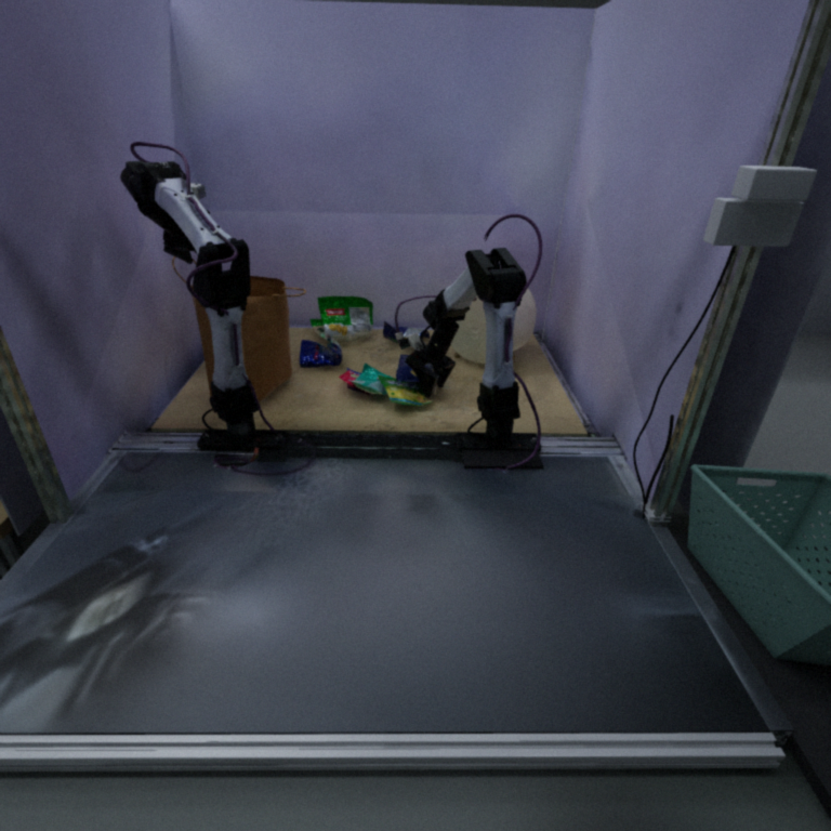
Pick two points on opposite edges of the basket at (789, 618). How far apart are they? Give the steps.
Actual size ≈ 28.1 cm
Edges: (759, 468), (759, 638)
Size in pixels = 638 − 468 = 170 px
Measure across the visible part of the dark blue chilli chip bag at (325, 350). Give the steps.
Actual size ≈ 13.2 cm
Edges: (299, 352), (341, 350)
Size in pixels = √((341 − 299)² + (352 − 350)²) = 42 px
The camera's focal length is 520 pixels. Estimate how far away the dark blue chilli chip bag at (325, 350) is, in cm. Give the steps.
Distance from the camera = focal length × actual size ÷ size in pixels = 520 × 13.2 ÷ 42 = 163.4 cm
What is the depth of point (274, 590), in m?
0.872
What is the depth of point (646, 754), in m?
0.663
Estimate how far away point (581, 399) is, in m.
1.550
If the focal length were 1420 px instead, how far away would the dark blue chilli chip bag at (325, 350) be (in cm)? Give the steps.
Distance from the camera = focal length × actual size ÷ size in pixels = 1420 × 13.2 ÷ 42 = 446.3 cm
